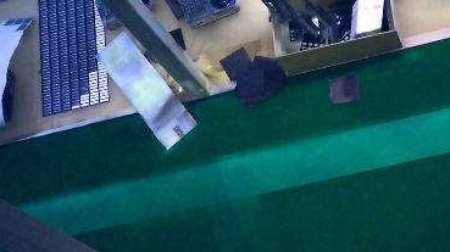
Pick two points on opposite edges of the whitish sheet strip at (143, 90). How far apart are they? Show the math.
True span ≈ 7.9 cm
Edge pixels: (130, 101), (161, 77)
Span in pixels = √((161 − 130)² + (101 − 77)²) = 39 px
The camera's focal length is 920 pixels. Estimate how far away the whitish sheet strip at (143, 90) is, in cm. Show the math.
Depth = focal length × true span / span in pixels = 920 × 7.9 / 39 = 186.4 cm
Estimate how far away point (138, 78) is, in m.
1.844
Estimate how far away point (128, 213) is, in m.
1.768
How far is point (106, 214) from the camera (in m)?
1.779
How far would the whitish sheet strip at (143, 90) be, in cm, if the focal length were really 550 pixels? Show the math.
Depth = focal length × true span / span in pixels = 550 × 7.9 / 39 = 111.4 cm
